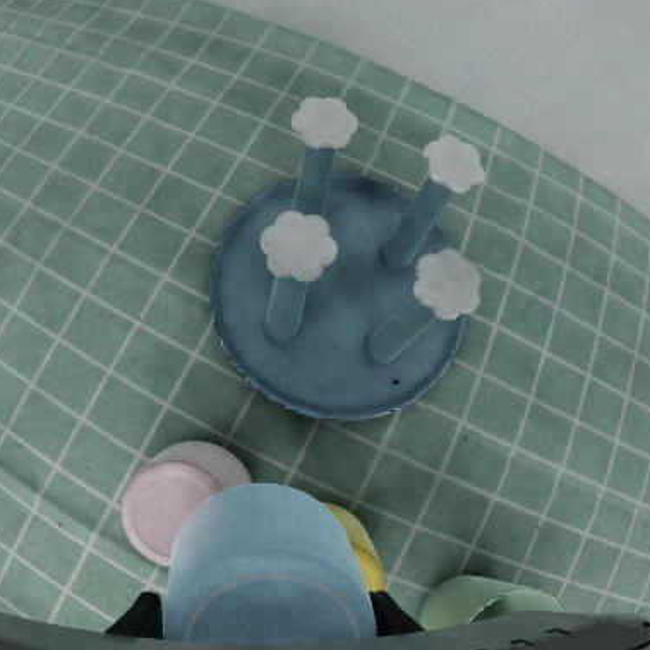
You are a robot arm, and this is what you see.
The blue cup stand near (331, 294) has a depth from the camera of 34 cm.
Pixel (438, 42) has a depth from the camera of 35 cm.
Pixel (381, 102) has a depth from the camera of 39 cm.
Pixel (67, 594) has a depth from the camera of 26 cm.
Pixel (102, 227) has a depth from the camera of 33 cm.
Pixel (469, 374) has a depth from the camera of 34 cm.
